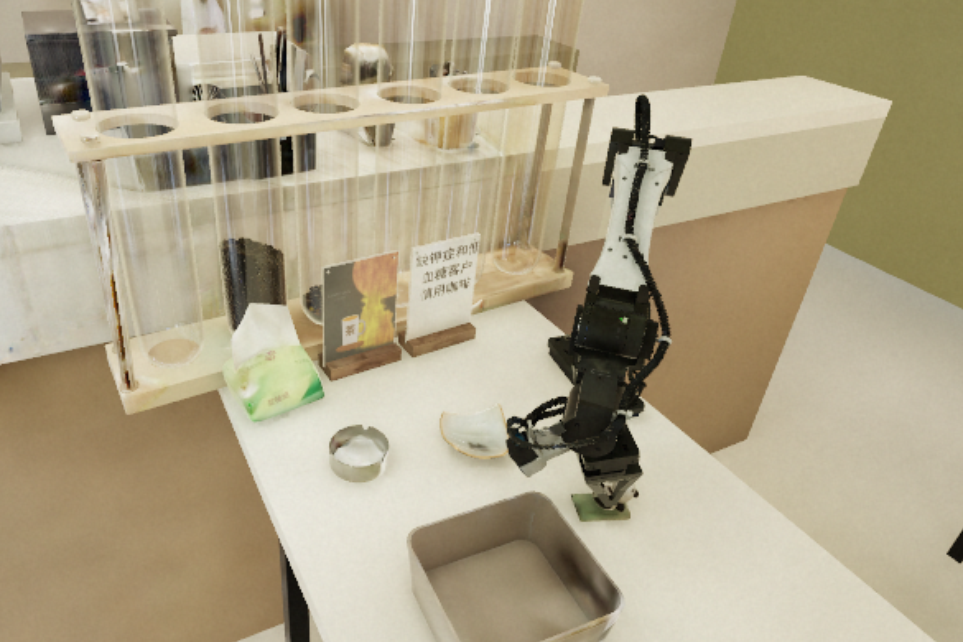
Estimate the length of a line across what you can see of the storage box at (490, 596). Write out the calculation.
True span ≈ 19.4 cm
Edges: (428, 623), (592, 554)
Span in the image = √((592 - 428)² + (623 - 554)²) = 178 px
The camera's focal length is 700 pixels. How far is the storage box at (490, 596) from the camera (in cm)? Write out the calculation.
Distance from the camera = focal length × true span / span in the image = 700 × 19.4 / 178 = 76.3 cm
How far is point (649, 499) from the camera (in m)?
0.935
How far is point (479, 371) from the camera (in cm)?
115.6
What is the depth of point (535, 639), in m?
0.752
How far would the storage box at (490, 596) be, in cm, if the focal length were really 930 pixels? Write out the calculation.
Distance from the camera = focal length × true span / span in the image = 930 × 19.4 / 178 = 101.4 cm
